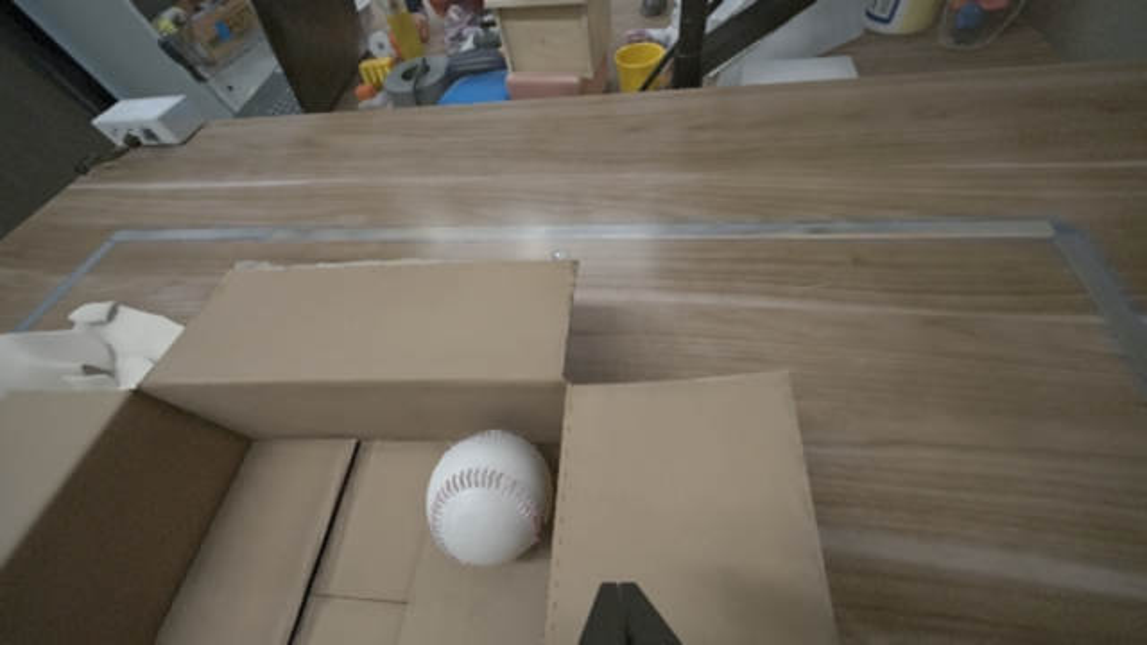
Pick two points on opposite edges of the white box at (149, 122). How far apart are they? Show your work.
True size ≈ 8.1 cm
Edges: (147, 98), (151, 146)
Size in pixels = √((151 - 147)² + (146 - 98)²) = 48 px
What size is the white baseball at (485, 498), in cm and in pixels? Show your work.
True size ≈ 6.8 cm
Edges: (426, 498), (551, 498)
Size in pixels = 551 - 426 = 125 px
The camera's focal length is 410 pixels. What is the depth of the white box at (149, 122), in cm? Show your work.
Depth = focal length × true size / size in pixels = 410 × 8.1 / 48 = 69.2 cm
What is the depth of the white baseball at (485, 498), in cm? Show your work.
Depth = focal length × true size / size in pixels = 410 × 6.8 / 125 = 22.3 cm
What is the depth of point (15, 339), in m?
0.368
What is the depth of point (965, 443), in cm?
26.1
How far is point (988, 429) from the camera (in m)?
0.264
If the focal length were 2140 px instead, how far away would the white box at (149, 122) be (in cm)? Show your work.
Depth = focal length × true size / size in pixels = 2140 × 8.1 / 48 = 361.1 cm
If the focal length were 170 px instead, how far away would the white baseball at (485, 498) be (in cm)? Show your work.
Depth = focal length × true size / size in pixels = 170 × 6.8 / 125 = 9.2 cm
